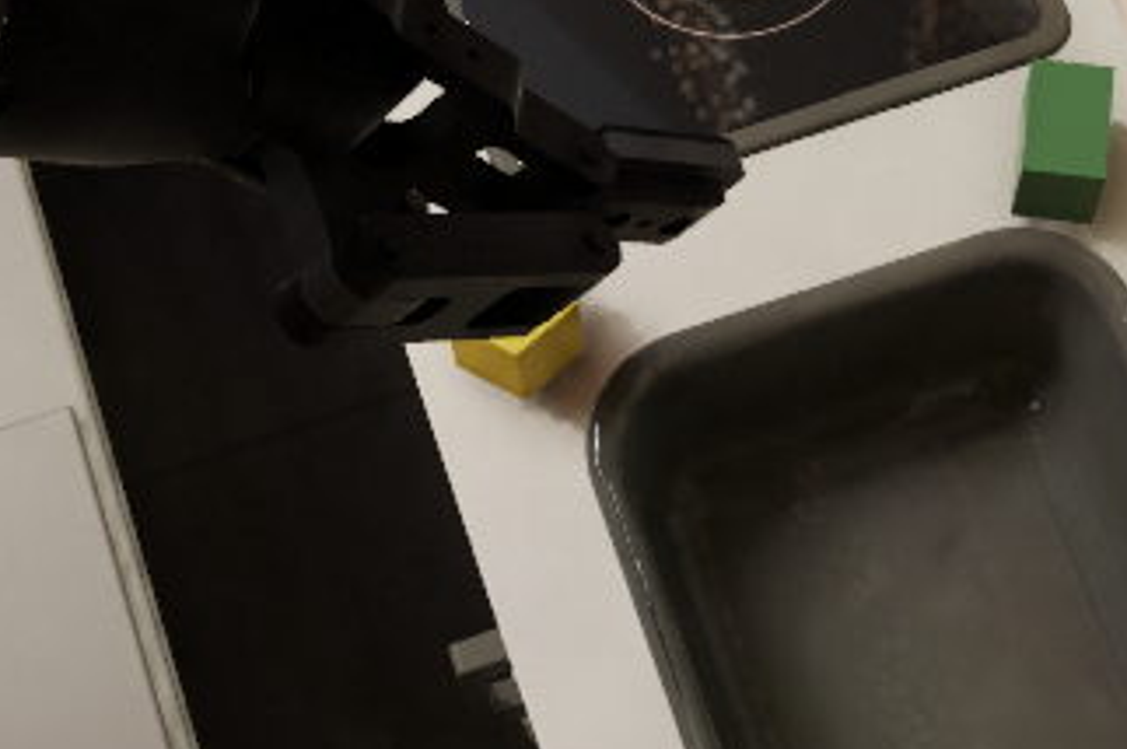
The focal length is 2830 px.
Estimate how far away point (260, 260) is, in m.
1.498
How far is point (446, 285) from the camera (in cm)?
46.0
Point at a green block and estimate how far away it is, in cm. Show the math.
Location: (1048, 176)
Endpoints: (1055, 219), (1071, 63)
Size in the image = sqrt((1071 - 1055)**2 + (219 - 63)**2) = 157 px
True size ~ 5.1 cm
Distance from the camera = focal length * true size / size in the image = 2830 * 5.1 / 157 = 91.9 cm
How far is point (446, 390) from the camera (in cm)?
88.2
